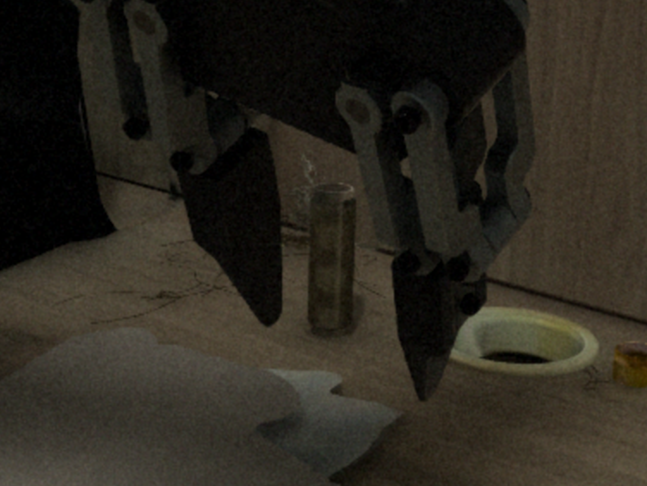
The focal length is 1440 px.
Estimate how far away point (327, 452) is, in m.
0.48
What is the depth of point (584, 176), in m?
0.63
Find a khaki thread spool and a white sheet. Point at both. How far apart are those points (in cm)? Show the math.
Khaki thread spool: pixel (338, 299), depth ≈ 58.2 cm
White sheet: pixel (73, 467), depth ≈ 43.6 cm
Offset in the image plane ≈ 8.6 cm
Depth offset = 58.2 − 43.6 = 14.6 cm
Total distance = √(offset in the image plane² + depth offset²) = √(8.6² + 14.6²) = 16.9 cm
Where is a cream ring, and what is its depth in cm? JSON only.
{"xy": [554, 354], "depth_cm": 63.0}
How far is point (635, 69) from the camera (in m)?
0.61
